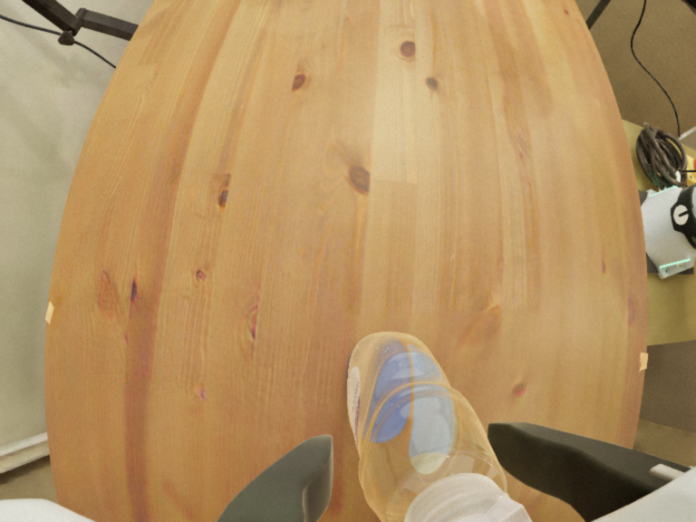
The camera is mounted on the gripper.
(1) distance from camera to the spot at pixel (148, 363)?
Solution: 0.287 metres.
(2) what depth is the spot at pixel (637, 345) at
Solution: 0.302 metres.
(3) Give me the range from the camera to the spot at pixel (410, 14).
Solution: 0.370 metres.
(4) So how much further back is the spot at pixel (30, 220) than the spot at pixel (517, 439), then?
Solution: 0.353 metres.
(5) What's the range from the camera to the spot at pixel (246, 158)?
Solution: 0.325 metres.
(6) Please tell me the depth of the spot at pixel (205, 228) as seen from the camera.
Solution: 0.312 metres.
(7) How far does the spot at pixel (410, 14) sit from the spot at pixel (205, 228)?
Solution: 0.381 metres.
